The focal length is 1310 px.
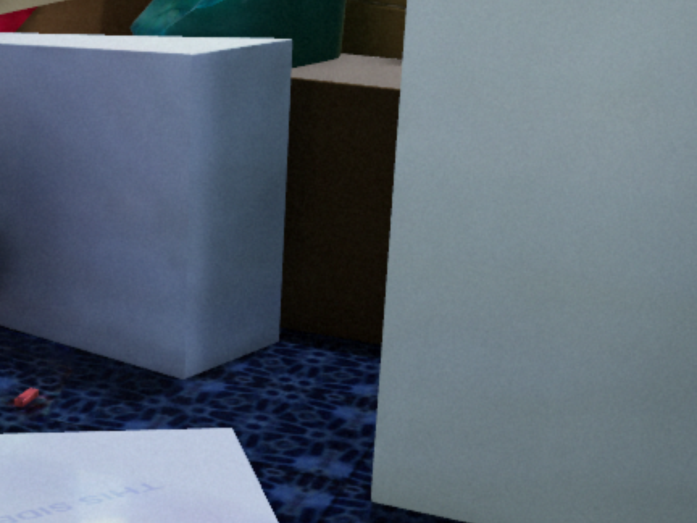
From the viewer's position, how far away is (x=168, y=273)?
1.495 meters

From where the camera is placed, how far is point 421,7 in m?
1.126

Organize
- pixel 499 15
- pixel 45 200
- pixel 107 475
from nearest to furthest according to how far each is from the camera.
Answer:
1. pixel 499 15
2. pixel 107 475
3. pixel 45 200

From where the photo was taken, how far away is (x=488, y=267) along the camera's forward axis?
1.175m

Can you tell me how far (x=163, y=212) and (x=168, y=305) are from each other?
0.112 meters

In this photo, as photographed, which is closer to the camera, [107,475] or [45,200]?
[107,475]

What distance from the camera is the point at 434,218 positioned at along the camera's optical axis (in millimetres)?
1177

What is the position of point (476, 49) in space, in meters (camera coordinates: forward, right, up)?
(1.123, 0.109, 0.182)

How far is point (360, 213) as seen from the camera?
1626 mm

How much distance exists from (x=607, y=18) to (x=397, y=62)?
689 millimetres

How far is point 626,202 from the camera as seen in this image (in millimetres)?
1123

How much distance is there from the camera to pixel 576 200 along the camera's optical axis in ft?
3.724

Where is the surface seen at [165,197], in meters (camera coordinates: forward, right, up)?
(1.469, -0.207, 0.072)

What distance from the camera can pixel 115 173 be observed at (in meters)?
1.493

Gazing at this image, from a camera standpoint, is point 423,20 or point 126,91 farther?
point 126,91

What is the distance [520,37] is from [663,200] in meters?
0.182

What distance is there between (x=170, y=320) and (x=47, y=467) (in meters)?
0.283

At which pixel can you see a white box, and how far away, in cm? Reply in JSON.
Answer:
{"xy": [58, 186], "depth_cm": 153.8}
